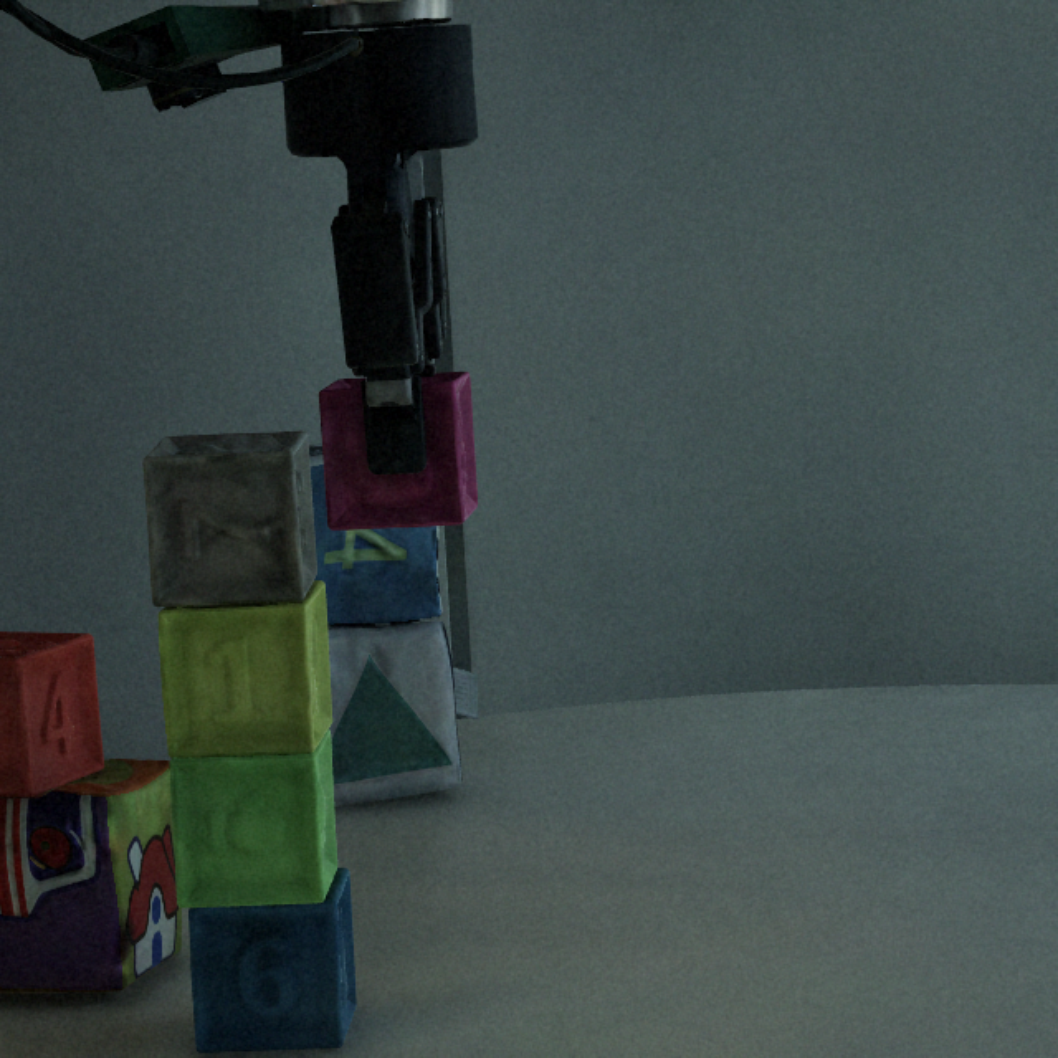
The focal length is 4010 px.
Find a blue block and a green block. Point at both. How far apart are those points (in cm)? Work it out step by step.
Blue block: pixel (303, 1000), depth ≈ 146.5 cm
Green block: pixel (227, 834), depth ≈ 145.6 cm
Offset across the image ≈ 6.7 cm
Depth offset = 146.5 - 145.6 = 0.9 cm
Total distance = sqrt(offset across the image^2 + depth offset^2) = sqrt(6.7^2 + 0.9^2) = 6.8 cm
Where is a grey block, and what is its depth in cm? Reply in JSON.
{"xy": [232, 528], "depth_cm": 144.4}
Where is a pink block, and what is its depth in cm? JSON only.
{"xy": [438, 496], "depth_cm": 156.3}
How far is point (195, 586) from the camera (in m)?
1.45
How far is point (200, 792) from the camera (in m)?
1.46
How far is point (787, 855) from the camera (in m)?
1.73
